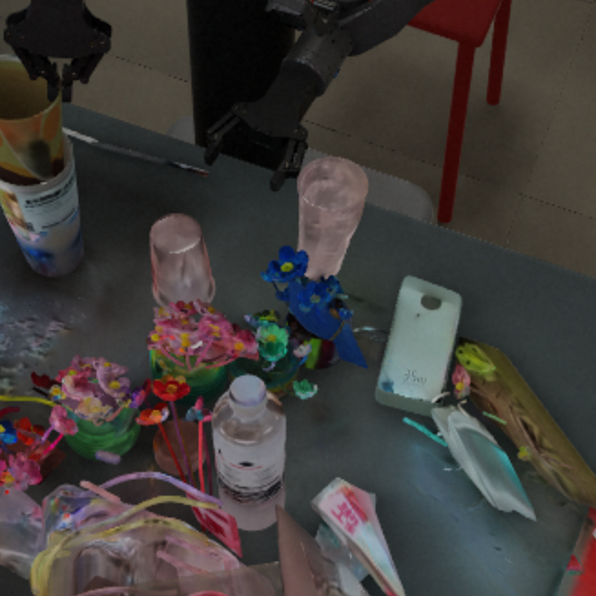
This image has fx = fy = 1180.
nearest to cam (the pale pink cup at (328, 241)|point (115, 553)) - point (115, 553)
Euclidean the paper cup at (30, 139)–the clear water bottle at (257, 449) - 0.36 m
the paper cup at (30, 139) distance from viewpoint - 1.10 m
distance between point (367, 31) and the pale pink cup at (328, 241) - 0.28 m
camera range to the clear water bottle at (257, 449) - 0.99 m
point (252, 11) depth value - 1.37 m
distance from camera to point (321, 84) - 1.34 m
